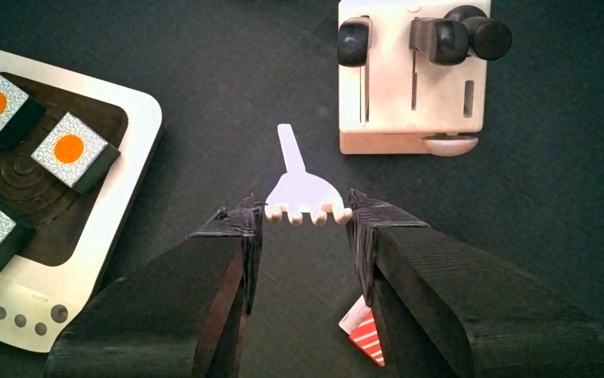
Query: what is distance of the point at (x=169, y=47) to the camera
Use millimetres. Return JSON.
Result: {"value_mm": 413}
Query: how far is it the toy spoon at (x=442, y=143) to the toy fork at (x=287, y=197)
Use millimetres. Return JSON.
Result: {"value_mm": 139}
Query: Please give distance of the toy kitchen knife at (x=445, y=49) from the point at (x=71, y=55). Use millimetres. Return JSON.
Result: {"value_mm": 318}
Query: Is the toy kitchen knife at (x=445, y=49) in excess of 450 mm from the lens? Return JSON.
Result: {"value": false}
Query: Would you say the toy spoon at (x=442, y=143) or the toy fork at (x=287, y=197) is farther from the camera? Return JSON.
Result: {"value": "toy spoon"}
Query: What's the distance from my viewpoint to the point at (x=169, y=183) in millimetres? Return JSON.
Result: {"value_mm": 386}
Query: The point at (x=483, y=240) — depth in millimetres? Return JSON.
Result: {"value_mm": 358}
